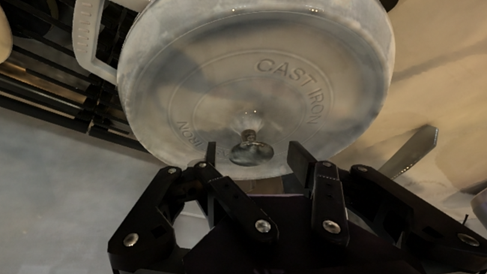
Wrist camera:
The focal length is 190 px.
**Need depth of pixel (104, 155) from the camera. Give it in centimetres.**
About 45.5 centimetres

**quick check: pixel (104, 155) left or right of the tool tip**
Left

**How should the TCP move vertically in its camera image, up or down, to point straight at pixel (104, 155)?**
Down

